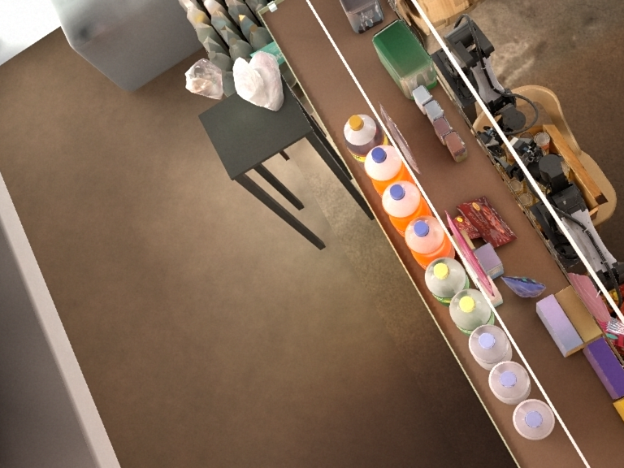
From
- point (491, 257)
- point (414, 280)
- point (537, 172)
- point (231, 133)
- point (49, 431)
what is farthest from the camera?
point (231, 133)

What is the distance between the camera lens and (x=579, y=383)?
6.398 ft

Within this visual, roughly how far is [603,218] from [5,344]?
2.525 metres

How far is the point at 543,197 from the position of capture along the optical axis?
5.471 feet

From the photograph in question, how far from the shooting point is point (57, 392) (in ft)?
3.438

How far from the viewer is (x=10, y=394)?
3.491 ft

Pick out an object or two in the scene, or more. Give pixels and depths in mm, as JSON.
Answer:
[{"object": "water bottle", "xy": [507, 377], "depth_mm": 1660}, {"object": "dark red packet", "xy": [499, 229], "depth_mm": 2058}, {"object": "box", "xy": [558, 333], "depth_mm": 1840}, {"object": "soda bottle", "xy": [443, 287], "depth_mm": 1810}]

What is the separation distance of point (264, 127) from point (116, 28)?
1389 mm

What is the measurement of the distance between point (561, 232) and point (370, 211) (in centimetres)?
131.2

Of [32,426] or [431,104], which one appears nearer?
[32,426]

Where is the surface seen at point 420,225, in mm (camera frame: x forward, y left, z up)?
(1786, -230, 18)

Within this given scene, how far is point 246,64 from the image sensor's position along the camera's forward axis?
2.541 meters

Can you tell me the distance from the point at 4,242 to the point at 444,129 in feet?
4.082

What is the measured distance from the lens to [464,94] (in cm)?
276.3

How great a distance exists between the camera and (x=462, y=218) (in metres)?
2.080

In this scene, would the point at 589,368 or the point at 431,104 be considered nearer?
the point at 589,368

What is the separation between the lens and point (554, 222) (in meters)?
2.501

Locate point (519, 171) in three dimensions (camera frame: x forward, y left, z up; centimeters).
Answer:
(235.3, -57.8, 17.6)
